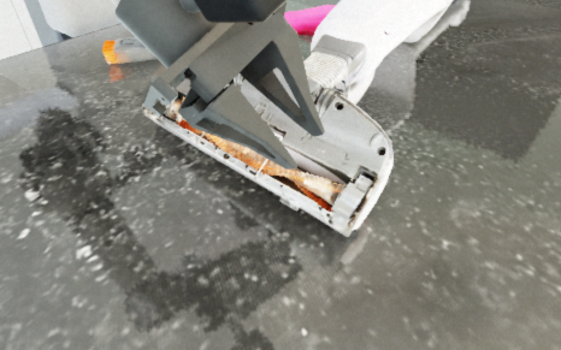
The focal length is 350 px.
* **Euclidean distance pixel (556,193) to pixel (267,333) (cm):** 33
* **lens-to-pixel (267,333) distance (cm):** 24
* **lens-to-pixel (556,193) distance (cm):** 35
* **Euclidean distance pixel (217,182) to pixel (426,274) (cm):** 20
* **depth at pixel (426,274) (cm):** 28
* **closer to viewer pixel (341,72) vs pixel (395,215):** pixel (395,215)
* **pixel (217,182) depth estimate (cm):** 34
